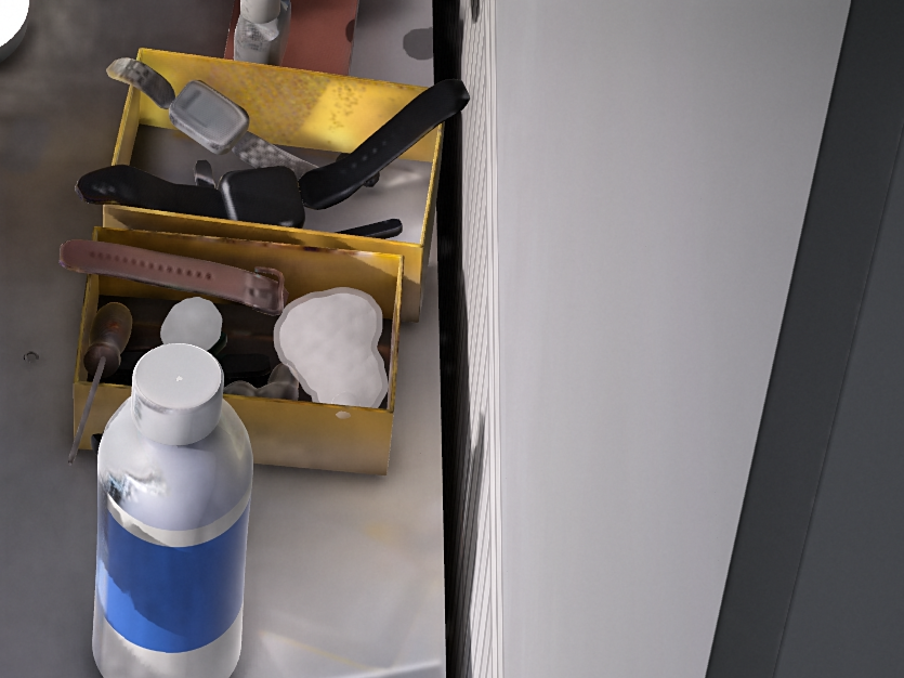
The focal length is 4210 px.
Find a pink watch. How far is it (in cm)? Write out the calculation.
Position in the image: (86, 252)
Opposite edges: (60, 245), (288, 295)
Apparent size = √((288 − 60)² + (295 − 245)²) = 233 px
True size ≈ 10.6 cm
Depth = focal length × true size ÷ apparent size = 4210 × 10.6 ÷ 233 = 191.5 cm
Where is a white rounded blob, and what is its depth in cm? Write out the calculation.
Position in the image: (324, 346)
Opposite edges: (278, 354), (376, 345)
Apparent size = √((376 − 278)² + (354 − 345)²) = 98 px
True size ≈ 4.5 cm
Depth = focal length × true size ÷ apparent size = 4210 × 4.5 ÷ 98 = 193.3 cm
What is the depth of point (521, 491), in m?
1.559
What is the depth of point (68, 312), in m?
1.960
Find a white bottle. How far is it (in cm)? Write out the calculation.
Position in the image: (187, 547)
Opposite edges: (96, 551), (245, 555)
Apparent size = √((245 − 96)² + (555 − 551)²) = 149 px
True size ≈ 6.3 cm
Depth = focal length × true size ÷ apparent size = 4210 × 6.3 ÷ 149 = 178.0 cm
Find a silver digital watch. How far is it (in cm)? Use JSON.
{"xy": [197, 121], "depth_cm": 199.0}
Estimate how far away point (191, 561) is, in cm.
173.9
